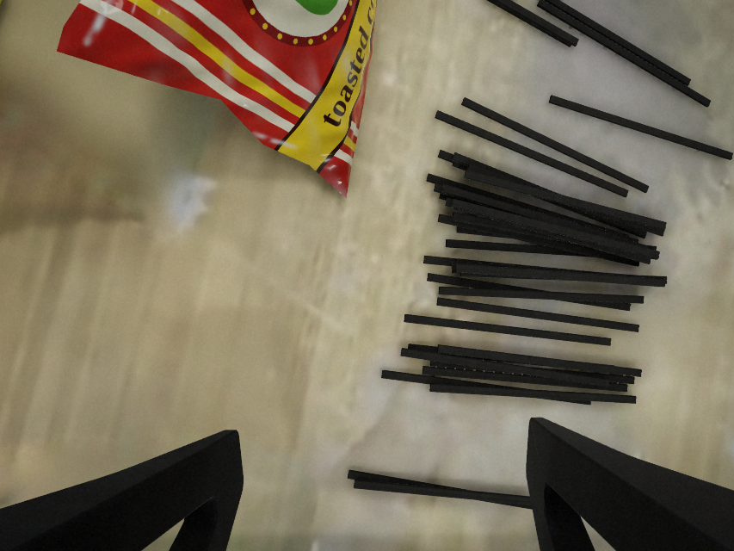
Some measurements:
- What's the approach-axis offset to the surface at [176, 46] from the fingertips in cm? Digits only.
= 9.6
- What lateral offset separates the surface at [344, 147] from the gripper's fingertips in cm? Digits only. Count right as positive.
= -2.9
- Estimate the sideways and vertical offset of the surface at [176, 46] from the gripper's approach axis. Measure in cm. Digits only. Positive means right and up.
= -7.4, 9.3
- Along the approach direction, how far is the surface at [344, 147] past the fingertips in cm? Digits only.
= 17.6
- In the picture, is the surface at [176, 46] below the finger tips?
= no
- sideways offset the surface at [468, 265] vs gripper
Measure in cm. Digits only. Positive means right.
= 3.5
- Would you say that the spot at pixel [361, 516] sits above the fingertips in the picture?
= no
